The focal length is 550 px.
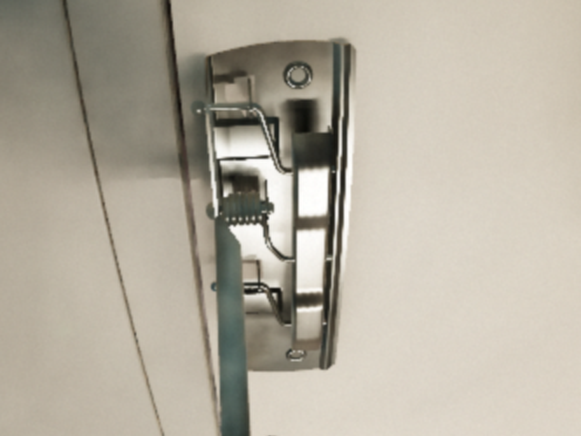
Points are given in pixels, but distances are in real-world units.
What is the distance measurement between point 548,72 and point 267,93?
6.5cm

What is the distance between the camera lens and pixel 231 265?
0.11 m

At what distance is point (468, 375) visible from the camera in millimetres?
177

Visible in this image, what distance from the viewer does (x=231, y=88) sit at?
10.8cm

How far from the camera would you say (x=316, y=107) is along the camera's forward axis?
0.11 metres

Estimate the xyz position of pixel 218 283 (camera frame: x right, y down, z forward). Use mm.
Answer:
(-14, 13, 106)

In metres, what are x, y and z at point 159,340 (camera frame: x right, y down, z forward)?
(-0.037, 0.036, 0.151)

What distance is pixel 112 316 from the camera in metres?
0.14

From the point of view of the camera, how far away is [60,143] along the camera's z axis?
0.368ft

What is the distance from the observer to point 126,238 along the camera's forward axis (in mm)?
129

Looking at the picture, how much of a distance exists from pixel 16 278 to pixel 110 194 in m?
0.04

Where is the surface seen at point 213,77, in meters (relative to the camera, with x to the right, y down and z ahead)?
(-0.015, -0.028, 0.106)

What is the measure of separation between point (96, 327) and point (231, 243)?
62mm

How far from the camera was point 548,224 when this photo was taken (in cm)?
14.0

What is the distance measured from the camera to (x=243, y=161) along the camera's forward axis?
0.12m

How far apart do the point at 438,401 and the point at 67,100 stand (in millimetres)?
156
